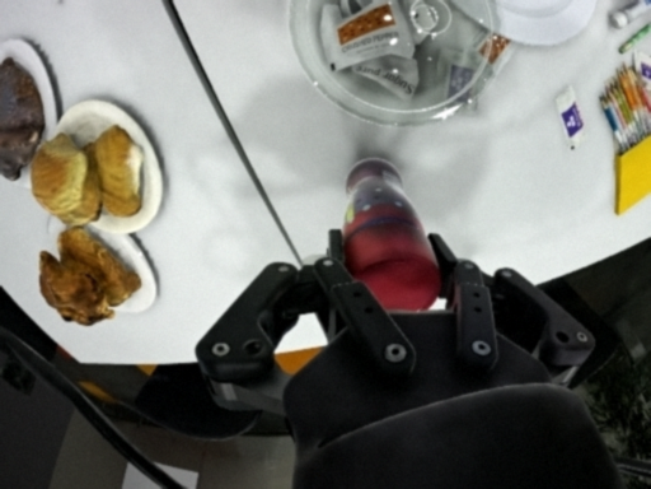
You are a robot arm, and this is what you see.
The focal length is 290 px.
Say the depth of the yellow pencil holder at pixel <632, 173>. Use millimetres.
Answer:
200 mm.
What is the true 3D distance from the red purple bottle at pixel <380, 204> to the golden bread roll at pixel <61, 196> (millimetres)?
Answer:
258 mm.
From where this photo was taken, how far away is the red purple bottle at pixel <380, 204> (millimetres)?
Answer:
157 mm.
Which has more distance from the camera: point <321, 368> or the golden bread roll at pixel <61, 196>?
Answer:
The golden bread roll at pixel <61, 196>.
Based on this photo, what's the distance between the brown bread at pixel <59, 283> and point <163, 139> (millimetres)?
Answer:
207 mm.
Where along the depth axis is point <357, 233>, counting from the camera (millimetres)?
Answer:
148 mm.
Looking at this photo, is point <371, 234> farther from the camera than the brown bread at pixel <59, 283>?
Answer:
No.
